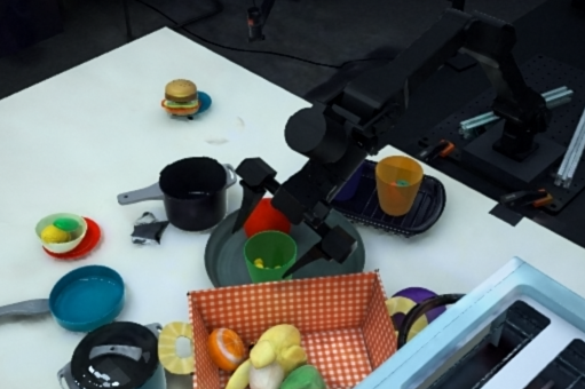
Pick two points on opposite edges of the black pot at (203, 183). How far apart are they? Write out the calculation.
Actual span ~ 11.1 cm
Opposite edges: (167, 218), (187, 157)
Apparent span = sqrt((187 - 167)**2 + (218 - 157)**2) = 64 px
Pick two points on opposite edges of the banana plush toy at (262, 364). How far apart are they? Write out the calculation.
Actual span ~ 5.7 cm
Opposite edges: (250, 352), (282, 383)
Apparent span = sqrt((282 - 250)**2 + (383 - 352)**2) = 45 px
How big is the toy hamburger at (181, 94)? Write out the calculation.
Actual span ~ 7.4 cm
Opposite edges: (181, 78), (181, 115)
Apparent span = 115 - 78 = 37 px
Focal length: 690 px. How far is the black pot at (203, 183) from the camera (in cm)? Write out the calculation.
Depth = focal length * actual span / apparent span = 690 * 11.1 / 64 = 119.7 cm
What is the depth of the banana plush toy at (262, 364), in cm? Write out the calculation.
Depth = focal length * actual span / apparent span = 690 * 5.7 / 45 = 87.4 cm
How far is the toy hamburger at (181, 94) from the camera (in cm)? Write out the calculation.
Depth = focal length * actual span / apparent span = 690 * 7.4 / 37 = 138.0 cm
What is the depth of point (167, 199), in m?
1.136
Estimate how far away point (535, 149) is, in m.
1.298
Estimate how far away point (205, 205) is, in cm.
113.0
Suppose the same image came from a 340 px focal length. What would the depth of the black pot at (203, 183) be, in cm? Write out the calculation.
Depth = focal length * actual span / apparent span = 340 * 11.1 / 64 = 59.0 cm
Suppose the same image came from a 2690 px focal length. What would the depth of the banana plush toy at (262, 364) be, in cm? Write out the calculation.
Depth = focal length * actual span / apparent span = 2690 * 5.7 / 45 = 340.7 cm
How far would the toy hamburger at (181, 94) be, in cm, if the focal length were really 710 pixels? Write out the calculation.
Depth = focal length * actual span / apparent span = 710 * 7.4 / 37 = 142.0 cm
